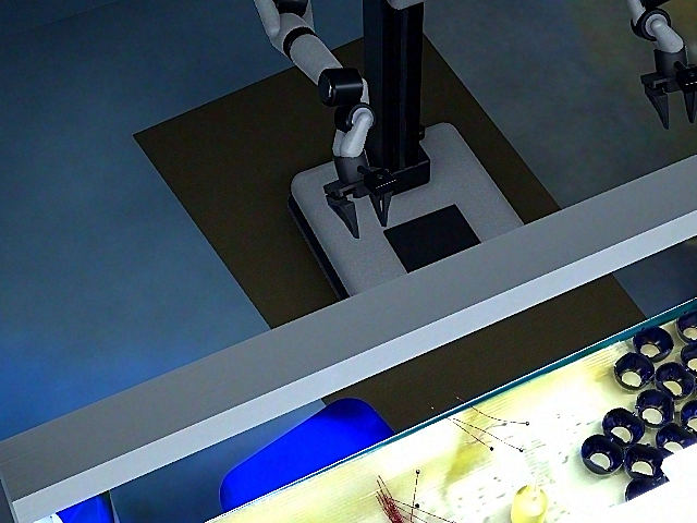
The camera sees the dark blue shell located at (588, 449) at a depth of 1.9 meters.
